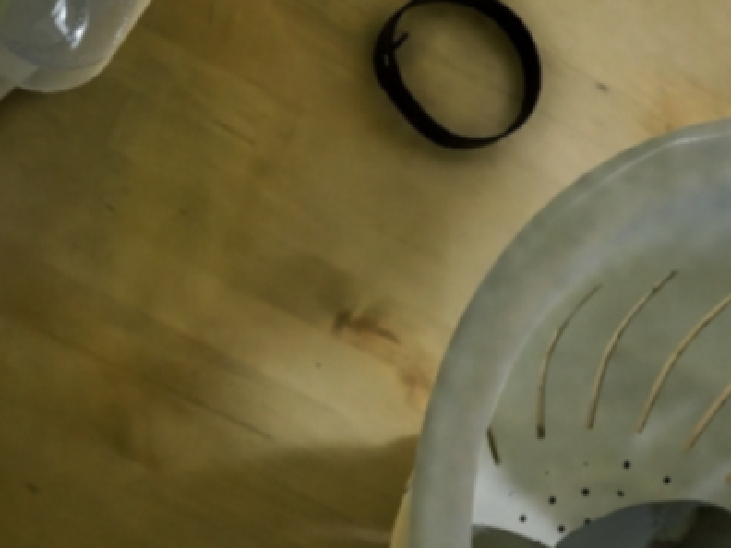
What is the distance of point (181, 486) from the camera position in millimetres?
625

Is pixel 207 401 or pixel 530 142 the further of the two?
pixel 530 142

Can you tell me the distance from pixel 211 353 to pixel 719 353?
17.0 cm

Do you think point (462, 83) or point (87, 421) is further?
point (462, 83)

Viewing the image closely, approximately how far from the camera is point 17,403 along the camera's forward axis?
613 millimetres

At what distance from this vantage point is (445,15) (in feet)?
2.338

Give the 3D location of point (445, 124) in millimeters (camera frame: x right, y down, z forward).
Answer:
(29, -54, 700)

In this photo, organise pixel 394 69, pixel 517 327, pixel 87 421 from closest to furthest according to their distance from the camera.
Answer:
pixel 517 327 → pixel 87 421 → pixel 394 69

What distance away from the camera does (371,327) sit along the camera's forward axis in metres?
0.667

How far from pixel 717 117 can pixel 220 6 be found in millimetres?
199

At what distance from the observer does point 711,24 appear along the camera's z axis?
757 millimetres

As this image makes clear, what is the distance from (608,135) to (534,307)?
224mm

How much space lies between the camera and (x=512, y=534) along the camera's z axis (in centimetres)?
61.3

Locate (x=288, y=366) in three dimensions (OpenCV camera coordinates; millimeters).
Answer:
(-26, 31, 651)

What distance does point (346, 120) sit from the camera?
68.5 centimetres

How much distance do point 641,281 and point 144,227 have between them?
0.539 ft

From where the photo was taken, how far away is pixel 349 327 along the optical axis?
0.663 metres
